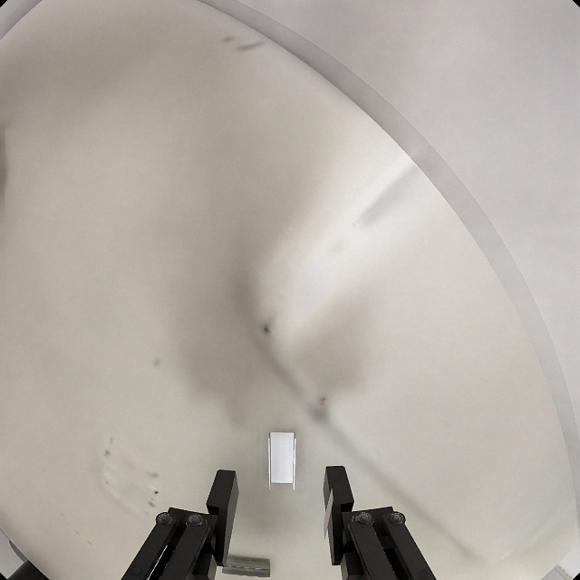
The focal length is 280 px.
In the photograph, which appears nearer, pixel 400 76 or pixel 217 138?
pixel 400 76

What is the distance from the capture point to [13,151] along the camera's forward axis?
0.124 metres

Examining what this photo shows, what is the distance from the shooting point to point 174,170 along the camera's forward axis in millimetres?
124

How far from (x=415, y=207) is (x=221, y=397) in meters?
0.131

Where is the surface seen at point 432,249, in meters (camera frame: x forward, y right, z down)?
(0.124, 0.070, -0.020)

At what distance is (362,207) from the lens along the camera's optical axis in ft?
0.408

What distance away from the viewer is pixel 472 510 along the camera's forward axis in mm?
122

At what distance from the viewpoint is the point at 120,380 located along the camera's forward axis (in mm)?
122

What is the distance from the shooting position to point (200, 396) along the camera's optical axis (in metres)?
0.123

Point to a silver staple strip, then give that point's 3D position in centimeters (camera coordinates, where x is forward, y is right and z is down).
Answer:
[278,472], at (12.1, -0.6, 9.3)

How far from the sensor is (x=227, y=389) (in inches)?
4.83

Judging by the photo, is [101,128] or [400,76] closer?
[400,76]

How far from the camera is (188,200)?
4.88 inches

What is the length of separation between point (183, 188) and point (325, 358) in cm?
10.6

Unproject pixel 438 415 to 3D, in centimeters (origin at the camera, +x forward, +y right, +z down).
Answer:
(12.3, 7.8, 6.6)

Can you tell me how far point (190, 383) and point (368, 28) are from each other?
17.7 centimetres

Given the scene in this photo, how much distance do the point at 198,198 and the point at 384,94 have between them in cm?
10.2
